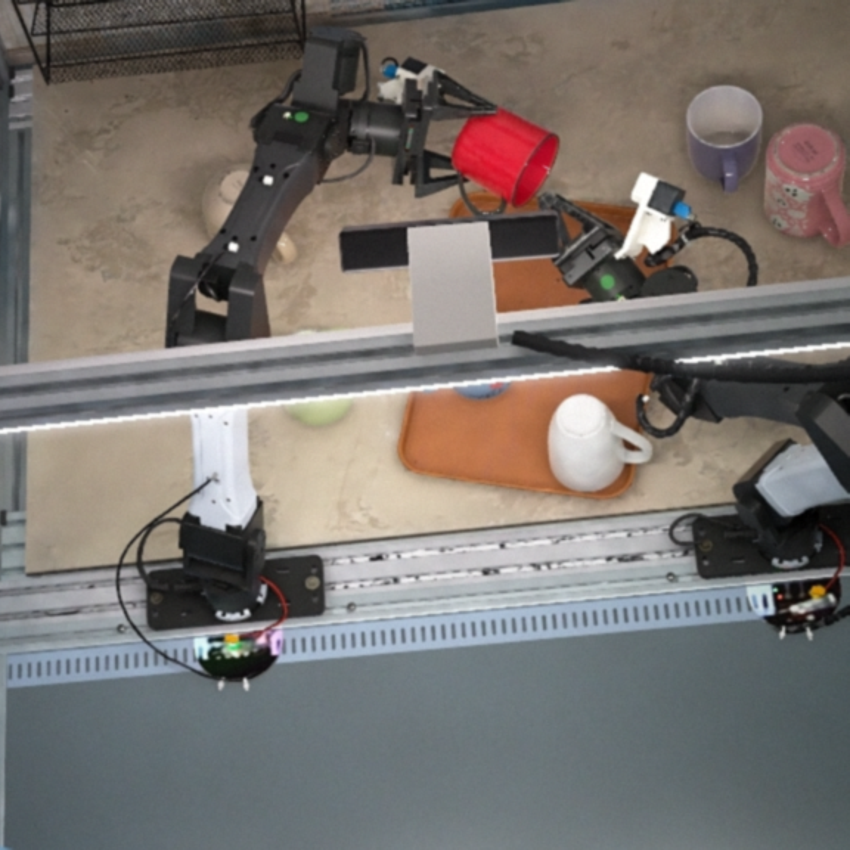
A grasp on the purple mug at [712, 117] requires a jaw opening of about 0.08 m.
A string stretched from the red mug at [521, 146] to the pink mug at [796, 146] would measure 0.37 m.
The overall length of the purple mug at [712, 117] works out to 0.12 m.
